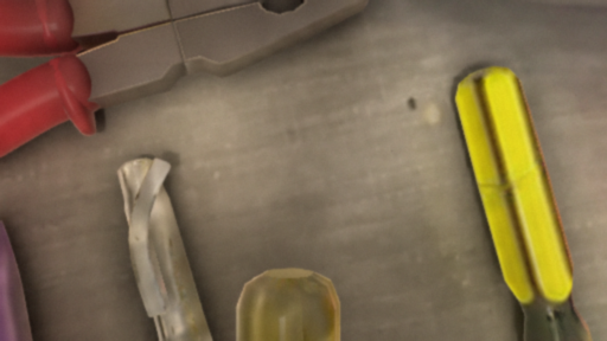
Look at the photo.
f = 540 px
**how far the yellow black screwdriver at (512,208) from the off-white elongated strip at (145,210)**
approximately 0.100 m

**Checking: how far is the spot at pixel (108,291) from the spot at pixel (521,244)?**
approximately 0.118 m

**Calculate the distance from the spot at pixel (199,132) to the spot at pixel (215,252).**
approximately 0.037 m

**camera to the spot at pixel (108,291) distance pls**
approximately 0.160 m

**Need depth of the off-white elongated strip at (145,210) from the camera.**
approximately 0.149 m

**What distance is the yellow black screwdriver at (512,208) from the camera at?**
approximately 0.148 m

**Let me check the distance from the spot at pixel (416,223) to the spot at pixel (98,29).**
approximately 0.108 m

**What's the range from the camera to the spot at pixel (199,132)?**
approximately 0.165 m

